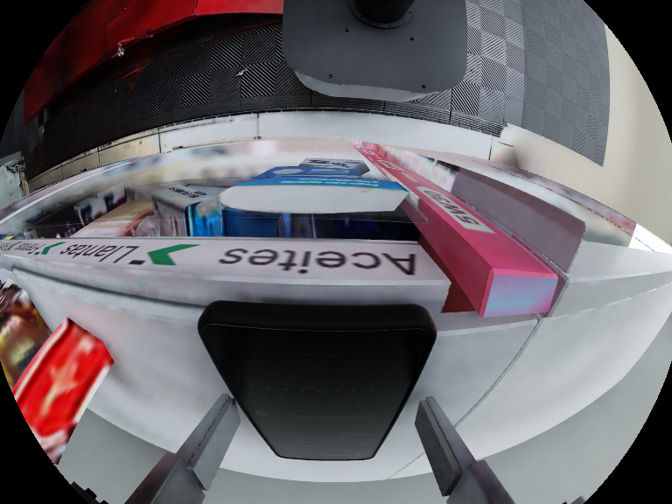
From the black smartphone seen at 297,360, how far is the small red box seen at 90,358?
~13.7 centimetres.
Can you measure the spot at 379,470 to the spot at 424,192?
~32.7 centimetres.
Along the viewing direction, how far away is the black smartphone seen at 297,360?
~7.4 centimetres.
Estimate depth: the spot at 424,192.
~16.7 centimetres.
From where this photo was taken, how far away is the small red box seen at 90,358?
~8.2 centimetres.
